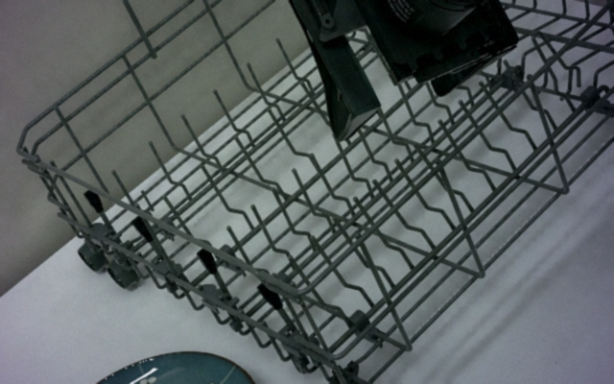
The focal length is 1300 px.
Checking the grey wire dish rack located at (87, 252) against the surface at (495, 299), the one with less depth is the surface at (495, 299).
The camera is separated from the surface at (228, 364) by 1.1 m.
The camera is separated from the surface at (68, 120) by 1.3 m.
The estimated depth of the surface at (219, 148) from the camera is 1.3 m.
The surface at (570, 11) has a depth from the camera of 1.4 m.
